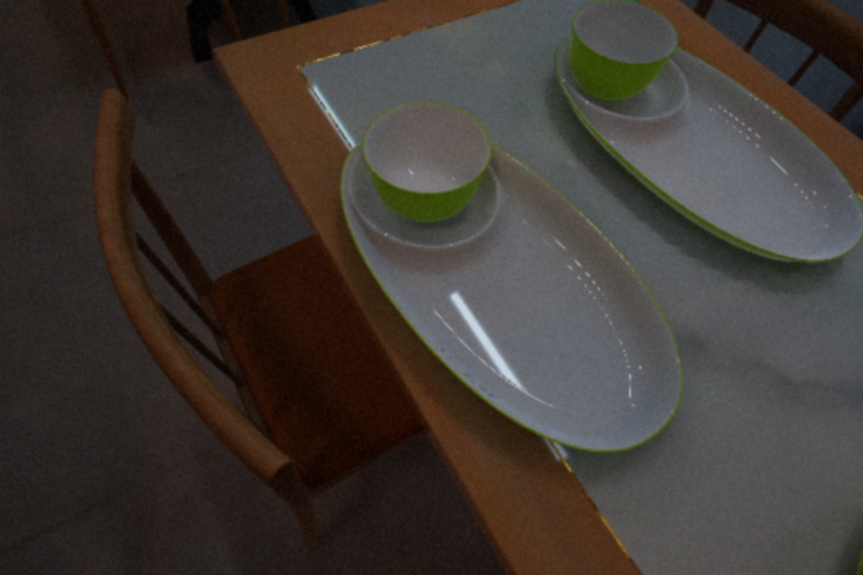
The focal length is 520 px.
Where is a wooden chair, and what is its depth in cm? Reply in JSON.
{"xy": [285, 302], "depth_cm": 79.7}
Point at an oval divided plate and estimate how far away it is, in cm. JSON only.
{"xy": [738, 191], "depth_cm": 53.5}
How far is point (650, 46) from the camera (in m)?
0.590
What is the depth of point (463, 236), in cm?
48.8
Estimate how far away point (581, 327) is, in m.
0.448
